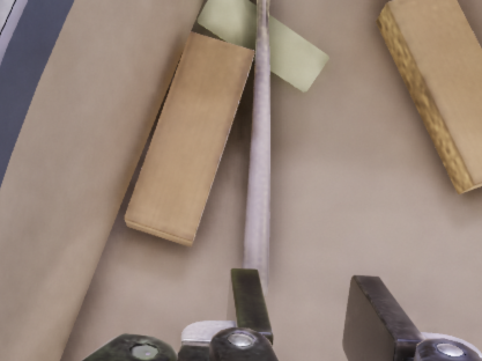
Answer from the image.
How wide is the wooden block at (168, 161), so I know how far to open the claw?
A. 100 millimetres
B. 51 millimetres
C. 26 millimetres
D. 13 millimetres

C. 26 millimetres

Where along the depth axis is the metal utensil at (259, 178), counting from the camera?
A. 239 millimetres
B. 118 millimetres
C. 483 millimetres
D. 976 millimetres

A. 239 millimetres

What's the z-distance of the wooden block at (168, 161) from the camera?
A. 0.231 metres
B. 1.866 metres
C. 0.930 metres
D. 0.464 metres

A. 0.231 metres

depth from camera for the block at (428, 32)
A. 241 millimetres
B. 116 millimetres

A. 241 millimetres

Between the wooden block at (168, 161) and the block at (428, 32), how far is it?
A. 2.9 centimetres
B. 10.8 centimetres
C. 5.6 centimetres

B. 10.8 centimetres

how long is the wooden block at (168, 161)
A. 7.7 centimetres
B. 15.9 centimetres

A. 7.7 centimetres

